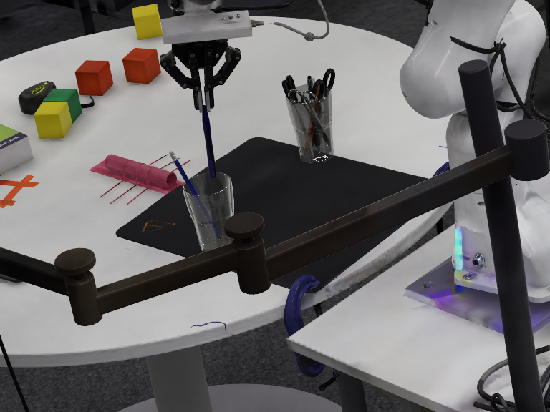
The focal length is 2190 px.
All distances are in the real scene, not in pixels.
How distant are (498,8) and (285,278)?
0.636 m

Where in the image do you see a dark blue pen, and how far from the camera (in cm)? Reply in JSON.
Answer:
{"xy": [208, 132], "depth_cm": 338.9}

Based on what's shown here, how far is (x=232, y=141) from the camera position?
3.844m

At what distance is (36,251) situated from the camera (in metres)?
3.610

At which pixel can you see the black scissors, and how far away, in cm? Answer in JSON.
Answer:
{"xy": [323, 89], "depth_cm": 366.0}

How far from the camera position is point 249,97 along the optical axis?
3.988 m

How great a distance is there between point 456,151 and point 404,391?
355 millimetres

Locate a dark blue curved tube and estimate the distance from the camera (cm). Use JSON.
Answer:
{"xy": [293, 310], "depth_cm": 331.9}

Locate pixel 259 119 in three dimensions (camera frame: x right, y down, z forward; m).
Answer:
(-0.027, -0.155, 3.906)

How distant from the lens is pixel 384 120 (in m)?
3.825

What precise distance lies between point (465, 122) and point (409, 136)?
2.043ft

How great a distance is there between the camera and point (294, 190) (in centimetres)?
364.8

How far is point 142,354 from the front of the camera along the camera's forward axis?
10.882ft

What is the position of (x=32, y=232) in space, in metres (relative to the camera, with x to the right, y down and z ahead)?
(-0.407, 0.044, 3.670)

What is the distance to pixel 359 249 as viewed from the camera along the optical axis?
135.66 inches

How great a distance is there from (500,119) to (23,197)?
3.321 feet

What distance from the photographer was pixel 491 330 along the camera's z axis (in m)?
3.149

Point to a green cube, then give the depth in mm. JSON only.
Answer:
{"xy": [59, 94], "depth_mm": 4006}

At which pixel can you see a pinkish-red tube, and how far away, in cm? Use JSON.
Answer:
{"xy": [148, 172], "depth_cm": 373.8}

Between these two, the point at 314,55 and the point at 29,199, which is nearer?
the point at 29,199

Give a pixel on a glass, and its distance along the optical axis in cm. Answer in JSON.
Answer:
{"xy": [312, 115], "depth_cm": 366.4}

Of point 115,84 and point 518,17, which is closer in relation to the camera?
point 518,17
